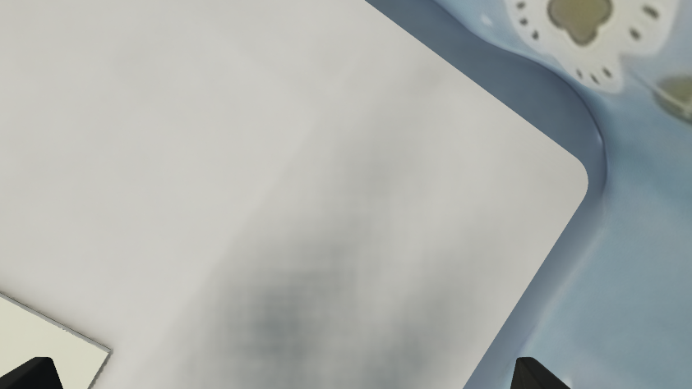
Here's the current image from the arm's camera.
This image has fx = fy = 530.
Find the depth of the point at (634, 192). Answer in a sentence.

It's roughly 31.0cm from the lens.

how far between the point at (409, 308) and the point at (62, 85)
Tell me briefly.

Close to 23.2cm.

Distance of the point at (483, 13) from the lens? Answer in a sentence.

Its depth is about 30.0cm.

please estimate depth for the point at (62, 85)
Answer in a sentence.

The camera is 28.6cm from the point at (62, 85).

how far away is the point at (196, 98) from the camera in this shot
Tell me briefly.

Depth: 29.6cm.

